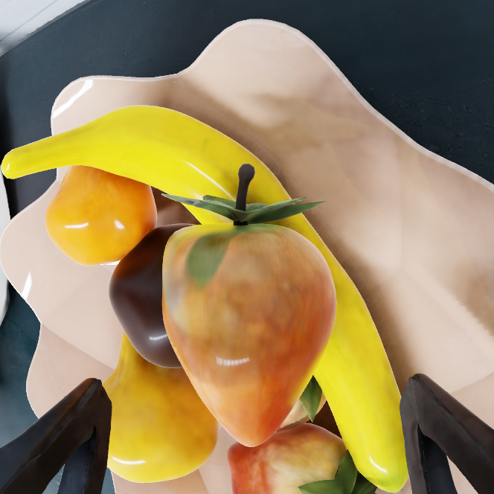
| the red fruit at 271,483 fingertip range | 6 centimeters |
| TCP lateral offset to the point at 416,303 | Right by 6 centimeters |
| left-right and up-down from the gripper axis to the red strawberry at 277,326 | Right by 1 centimeter; up by 2 centimeters |
| jaw tips to the point at 416,303 forward along the gripper's axis | 4 centimeters |
